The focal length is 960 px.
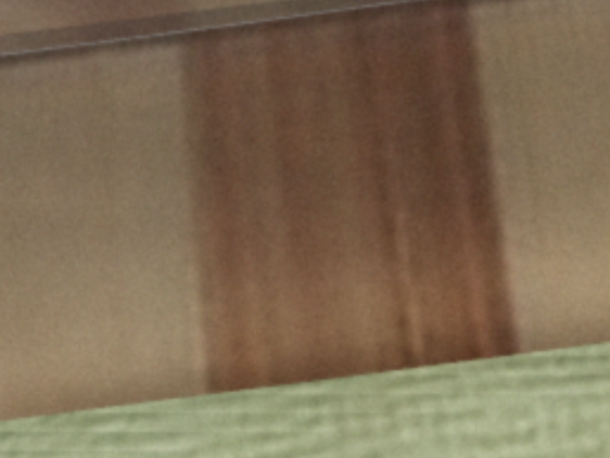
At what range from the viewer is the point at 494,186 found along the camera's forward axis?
3.64 inches

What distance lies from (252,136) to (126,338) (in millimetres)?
23

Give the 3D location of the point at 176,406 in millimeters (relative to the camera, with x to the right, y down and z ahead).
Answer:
(-11, 15, 88)

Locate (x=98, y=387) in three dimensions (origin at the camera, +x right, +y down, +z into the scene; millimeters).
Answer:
(-19, 15, 96)

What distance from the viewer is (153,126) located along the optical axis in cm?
9.8

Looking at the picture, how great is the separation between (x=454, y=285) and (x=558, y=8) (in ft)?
0.098

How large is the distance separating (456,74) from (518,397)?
3.3 cm

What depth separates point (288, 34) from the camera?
97mm

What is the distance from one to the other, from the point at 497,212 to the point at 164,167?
0.108 feet

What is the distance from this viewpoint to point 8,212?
0.325 ft

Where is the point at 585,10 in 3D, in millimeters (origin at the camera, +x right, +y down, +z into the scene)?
(28, -22, 93)

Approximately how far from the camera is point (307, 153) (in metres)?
0.096

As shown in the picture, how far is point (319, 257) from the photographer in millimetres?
94

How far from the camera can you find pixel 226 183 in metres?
0.096

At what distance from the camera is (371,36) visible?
9.6 centimetres

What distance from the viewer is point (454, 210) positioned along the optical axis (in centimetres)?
9.3
